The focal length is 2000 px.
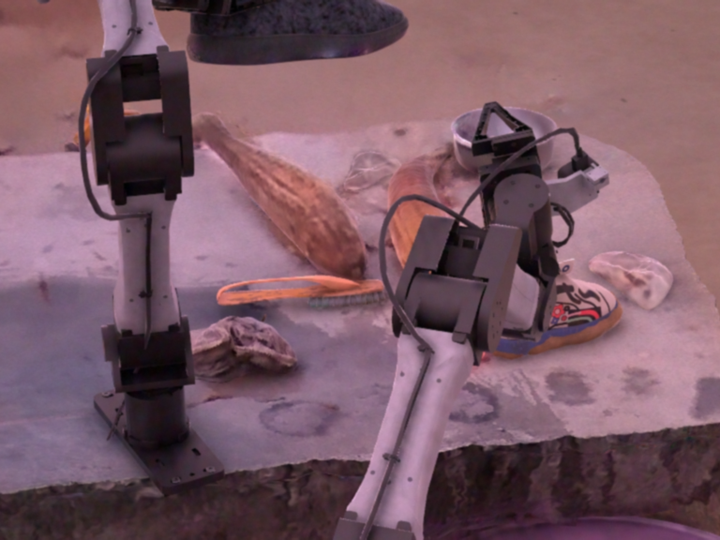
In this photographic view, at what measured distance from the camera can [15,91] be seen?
3779 millimetres

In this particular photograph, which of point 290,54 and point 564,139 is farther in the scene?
point 564,139

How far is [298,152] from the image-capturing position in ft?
8.96

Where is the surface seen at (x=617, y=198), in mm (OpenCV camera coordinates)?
(334, -93, 2597)

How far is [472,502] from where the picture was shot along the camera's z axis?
213.1 cm

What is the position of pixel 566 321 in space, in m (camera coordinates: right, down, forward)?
(0.233, 0.058, 2.258)

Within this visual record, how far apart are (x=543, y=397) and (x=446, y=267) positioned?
363 mm

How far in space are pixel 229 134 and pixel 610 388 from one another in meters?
0.73

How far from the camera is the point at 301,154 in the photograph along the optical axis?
8.939 feet

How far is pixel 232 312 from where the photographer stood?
7.688 ft

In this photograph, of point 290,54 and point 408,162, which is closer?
point 290,54

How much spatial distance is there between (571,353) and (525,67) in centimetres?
164.3

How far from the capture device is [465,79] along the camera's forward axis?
3.78m

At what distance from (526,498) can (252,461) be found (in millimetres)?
298

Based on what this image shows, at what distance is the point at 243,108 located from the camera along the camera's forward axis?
3.68 metres

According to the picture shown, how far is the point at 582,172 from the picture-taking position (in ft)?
7.03

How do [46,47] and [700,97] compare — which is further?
[46,47]
